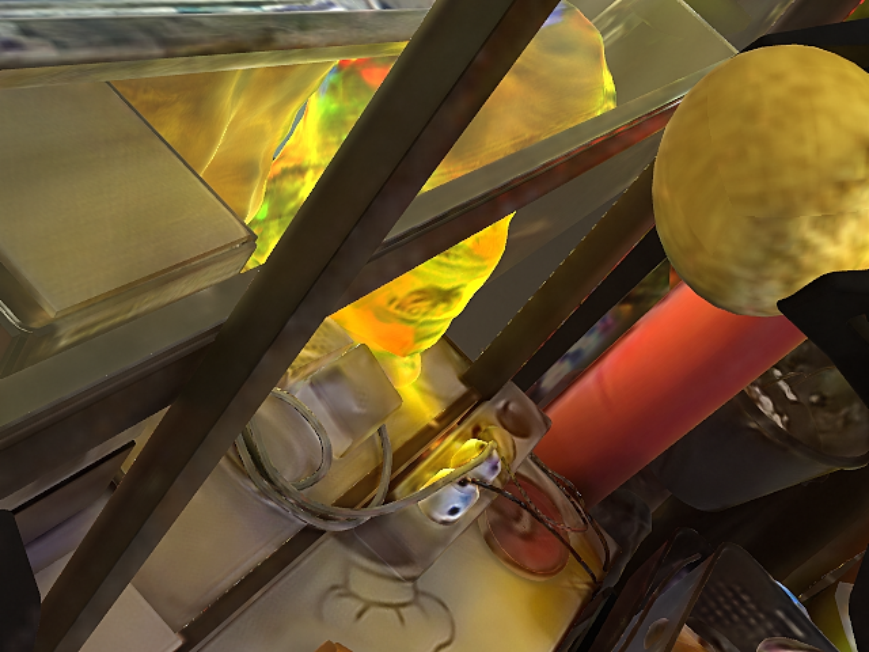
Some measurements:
please estimate depth for the surface at 63,46 Answer: 7.1 in
Give the along-axis distance from the fingertip plane to the surface at 775,245. Answer: 3.8 in
How far is the surface at 818,125 from the end effector fingertips? Answer: 4.9 in
left/right distance from the fingertips to the surface at 63,46 Answer: 2.7 in to the left
